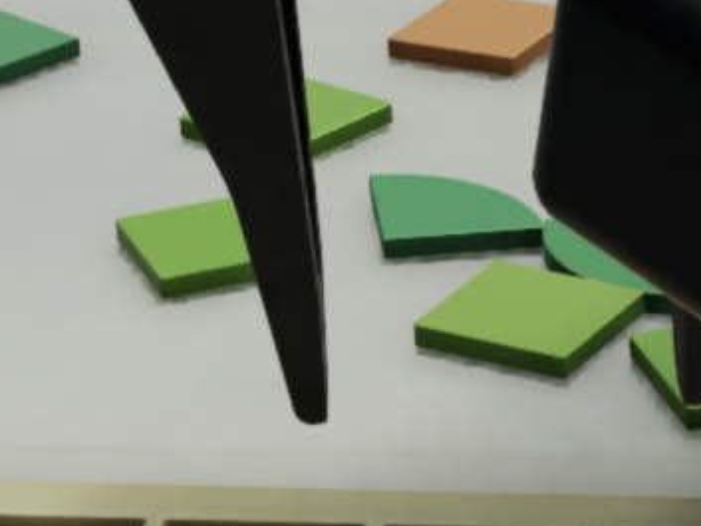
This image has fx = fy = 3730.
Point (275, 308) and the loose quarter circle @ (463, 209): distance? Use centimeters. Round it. 17 cm
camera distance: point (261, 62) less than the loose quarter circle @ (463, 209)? yes
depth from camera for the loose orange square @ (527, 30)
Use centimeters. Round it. 66 cm
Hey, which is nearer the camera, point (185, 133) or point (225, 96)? point (225, 96)
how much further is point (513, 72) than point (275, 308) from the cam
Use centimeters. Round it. 23 cm
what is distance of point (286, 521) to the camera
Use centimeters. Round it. 49 cm
